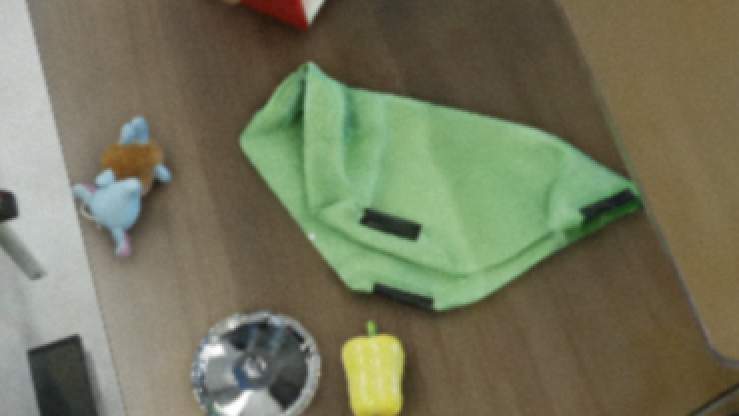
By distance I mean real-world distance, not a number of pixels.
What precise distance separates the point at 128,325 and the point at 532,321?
12.25 inches

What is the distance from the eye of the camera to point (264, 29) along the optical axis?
1169mm

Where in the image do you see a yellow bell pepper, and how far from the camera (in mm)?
[372,391], 982 mm

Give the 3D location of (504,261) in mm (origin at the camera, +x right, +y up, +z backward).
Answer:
(103, -41, -1052)

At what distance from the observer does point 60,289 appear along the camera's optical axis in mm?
1849

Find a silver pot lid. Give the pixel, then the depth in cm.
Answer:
[250, 371], 102.3 cm

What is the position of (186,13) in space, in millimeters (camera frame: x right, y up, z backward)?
(-157, 167, -1183)

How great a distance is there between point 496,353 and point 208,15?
0.390m

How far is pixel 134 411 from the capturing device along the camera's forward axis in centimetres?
103.1

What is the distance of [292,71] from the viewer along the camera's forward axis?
45.21 inches

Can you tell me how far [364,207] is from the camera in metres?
1.078

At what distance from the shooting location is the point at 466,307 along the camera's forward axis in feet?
3.425

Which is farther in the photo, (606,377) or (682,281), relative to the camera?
(606,377)

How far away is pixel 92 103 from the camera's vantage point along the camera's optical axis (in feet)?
3.780

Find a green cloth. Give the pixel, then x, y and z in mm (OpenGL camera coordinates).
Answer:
(354, 195), at (-12, 10, -1077)

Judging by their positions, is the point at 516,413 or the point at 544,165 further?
the point at 544,165

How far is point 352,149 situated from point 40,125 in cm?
98.5

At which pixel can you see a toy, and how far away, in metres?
(136, 151), 1.088 metres

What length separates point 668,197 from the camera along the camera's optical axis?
92.8cm

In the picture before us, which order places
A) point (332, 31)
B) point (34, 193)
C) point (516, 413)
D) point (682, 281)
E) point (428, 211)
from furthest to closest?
point (34, 193), point (332, 31), point (428, 211), point (516, 413), point (682, 281)

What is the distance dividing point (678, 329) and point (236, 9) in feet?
1.504
